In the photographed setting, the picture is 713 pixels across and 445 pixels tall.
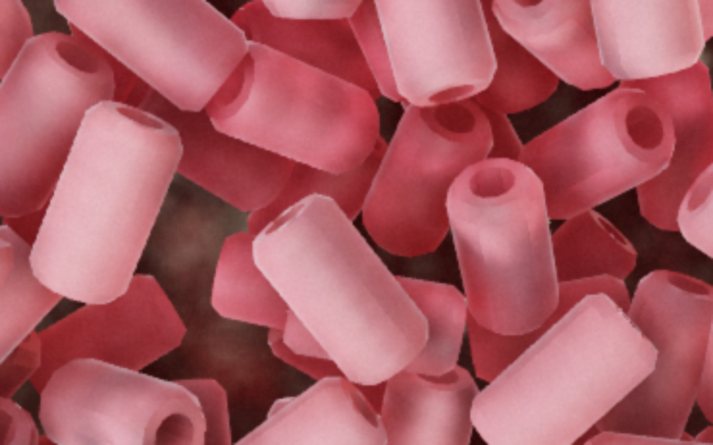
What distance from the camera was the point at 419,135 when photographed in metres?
0.08

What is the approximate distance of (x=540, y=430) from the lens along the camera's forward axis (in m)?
0.08

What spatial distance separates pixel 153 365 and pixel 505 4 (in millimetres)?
39

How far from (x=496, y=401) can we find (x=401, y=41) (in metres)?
0.02

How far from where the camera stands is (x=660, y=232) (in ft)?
0.32

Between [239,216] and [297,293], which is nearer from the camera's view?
[297,293]

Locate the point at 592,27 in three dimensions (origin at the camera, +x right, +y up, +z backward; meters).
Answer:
(0.013, 0.011, -0.079)

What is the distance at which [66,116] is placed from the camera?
79 mm

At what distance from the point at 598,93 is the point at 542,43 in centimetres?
1.9

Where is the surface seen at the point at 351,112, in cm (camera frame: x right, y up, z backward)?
(0.0, 0.7, -8.4)

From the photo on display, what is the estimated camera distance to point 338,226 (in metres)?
0.08

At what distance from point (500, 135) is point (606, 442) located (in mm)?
22

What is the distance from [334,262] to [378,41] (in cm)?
1.5

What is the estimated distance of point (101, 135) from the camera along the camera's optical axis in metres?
0.07

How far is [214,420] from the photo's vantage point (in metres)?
0.09

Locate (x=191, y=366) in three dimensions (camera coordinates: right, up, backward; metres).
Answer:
(-0.012, -0.010, -0.100)

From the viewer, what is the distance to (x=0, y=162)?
0.263 feet

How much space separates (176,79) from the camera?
78 millimetres
